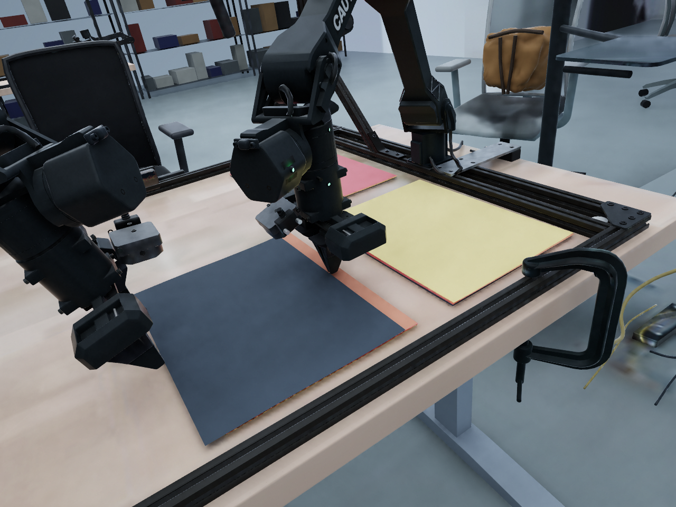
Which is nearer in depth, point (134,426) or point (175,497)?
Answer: Point (175,497)
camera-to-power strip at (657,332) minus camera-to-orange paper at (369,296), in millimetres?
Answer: Approx. 953 mm
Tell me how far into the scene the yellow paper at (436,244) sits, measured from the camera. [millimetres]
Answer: Approx. 641 mm
